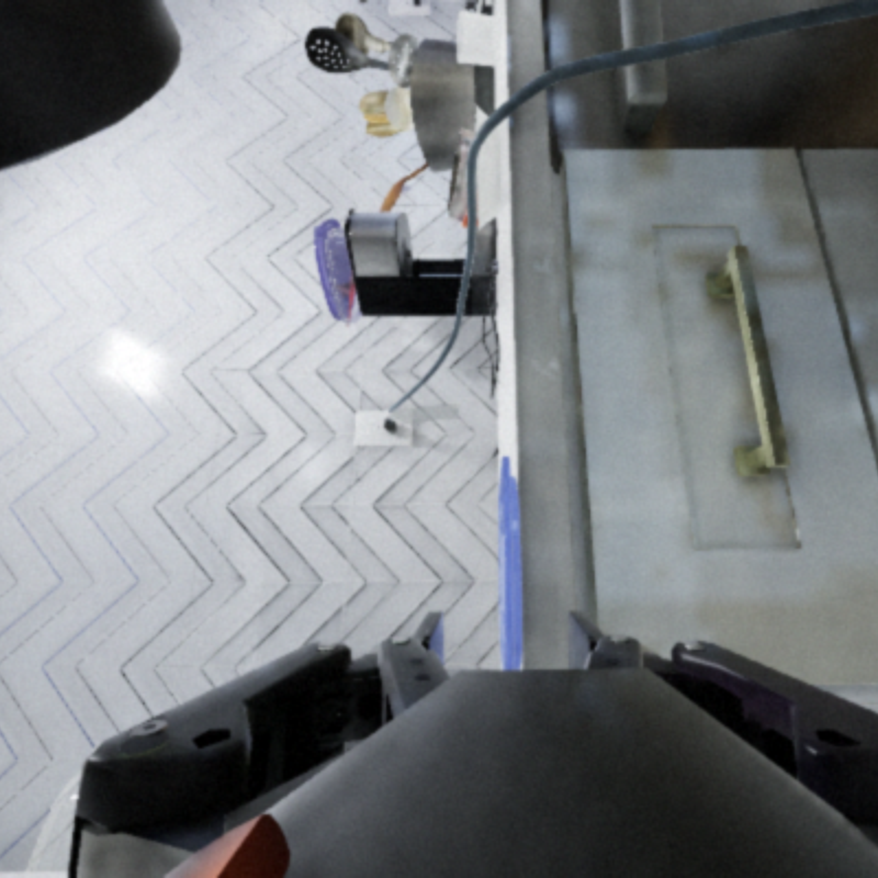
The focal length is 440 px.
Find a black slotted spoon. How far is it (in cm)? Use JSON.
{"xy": [334, 40], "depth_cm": 85.2}
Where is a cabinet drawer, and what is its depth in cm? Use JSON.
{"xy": [732, 394], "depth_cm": 29.6}
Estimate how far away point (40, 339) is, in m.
0.992
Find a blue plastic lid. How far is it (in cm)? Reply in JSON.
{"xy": [508, 512], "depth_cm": 22.6}
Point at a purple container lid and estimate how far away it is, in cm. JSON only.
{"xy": [334, 262], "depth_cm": 76.7}
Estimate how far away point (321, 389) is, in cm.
95.8
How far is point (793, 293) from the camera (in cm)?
31.5
